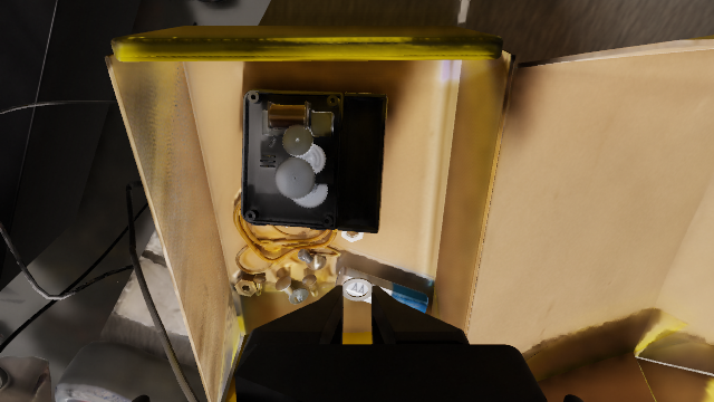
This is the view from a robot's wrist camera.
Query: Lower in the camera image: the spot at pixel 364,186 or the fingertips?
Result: The fingertips
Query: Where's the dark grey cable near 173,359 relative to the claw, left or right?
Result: Left
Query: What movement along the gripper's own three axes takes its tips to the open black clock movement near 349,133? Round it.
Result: Left by 0 cm, up by 7 cm and forward by 1 cm
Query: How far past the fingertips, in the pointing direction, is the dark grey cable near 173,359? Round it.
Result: ~1 cm
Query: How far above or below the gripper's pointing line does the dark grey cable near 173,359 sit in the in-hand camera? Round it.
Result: Down by 4 cm
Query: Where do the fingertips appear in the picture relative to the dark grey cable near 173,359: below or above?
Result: Above
